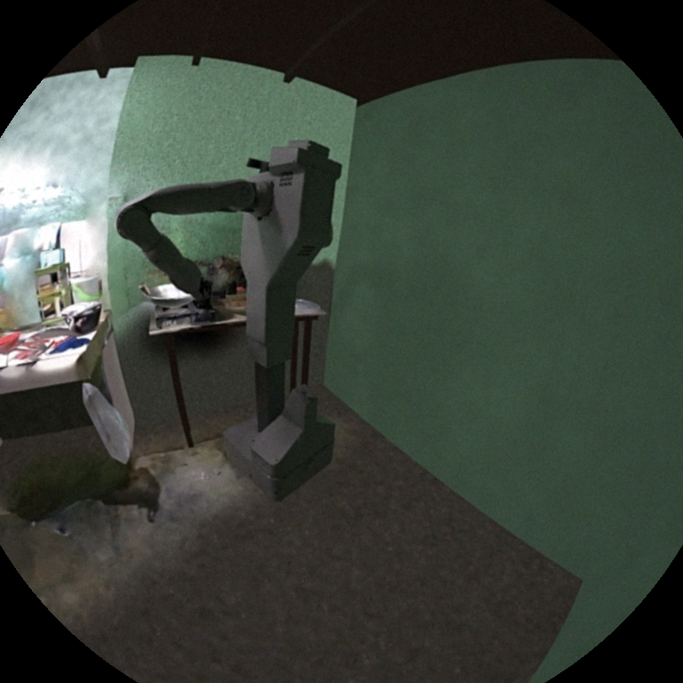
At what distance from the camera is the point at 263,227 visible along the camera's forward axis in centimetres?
103.7

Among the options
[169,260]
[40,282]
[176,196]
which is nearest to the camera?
[176,196]

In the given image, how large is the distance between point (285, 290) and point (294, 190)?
1.486 feet

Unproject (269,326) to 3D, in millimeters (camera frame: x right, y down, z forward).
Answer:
(-319, -65, 1191)

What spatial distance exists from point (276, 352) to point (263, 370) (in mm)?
124

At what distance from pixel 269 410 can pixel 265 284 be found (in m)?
0.670

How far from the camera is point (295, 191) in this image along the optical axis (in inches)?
35.13

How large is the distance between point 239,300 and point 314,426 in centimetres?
89.7

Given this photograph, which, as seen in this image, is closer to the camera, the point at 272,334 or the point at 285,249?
the point at 285,249

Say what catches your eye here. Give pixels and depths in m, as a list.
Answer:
- silver wok (169, 291): 1.352 m
- translucent plastic bag (117, 438): 0.858 m

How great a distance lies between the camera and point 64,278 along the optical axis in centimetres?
101.2

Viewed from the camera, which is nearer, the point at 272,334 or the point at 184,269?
the point at 184,269

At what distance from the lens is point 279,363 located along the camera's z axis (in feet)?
4.314

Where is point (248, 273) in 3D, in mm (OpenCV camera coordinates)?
(-420, -307, 1164)

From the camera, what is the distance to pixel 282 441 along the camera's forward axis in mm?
1238

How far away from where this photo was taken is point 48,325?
95.6 cm

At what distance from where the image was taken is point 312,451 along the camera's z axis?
1379 mm

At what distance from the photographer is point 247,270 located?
1.164 m
